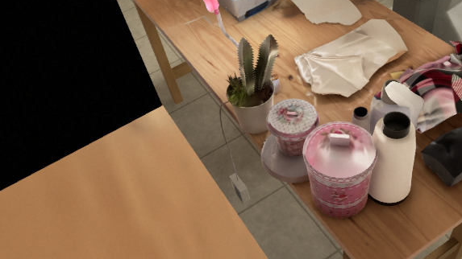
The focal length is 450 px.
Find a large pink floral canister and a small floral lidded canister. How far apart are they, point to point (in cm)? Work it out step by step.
Large pink floral canister: at (347, 155), depth ≈ 82.9 cm
Small floral lidded canister: at (283, 123), depth ≈ 97.9 cm
Difference across the image ≈ 11.8 cm
Depth difference = 97.9 − 82.9 = 15.0 cm
Total distance = √(difference across the image² + depth difference²) = √(11.8² + 15.0²) = 19.1 cm
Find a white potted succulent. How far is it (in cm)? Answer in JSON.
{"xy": [253, 103], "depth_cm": 106.2}
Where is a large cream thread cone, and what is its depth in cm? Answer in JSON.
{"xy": [393, 132], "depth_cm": 80.1}
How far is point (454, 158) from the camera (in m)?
0.906
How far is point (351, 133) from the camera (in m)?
0.863
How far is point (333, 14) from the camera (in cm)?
140.4
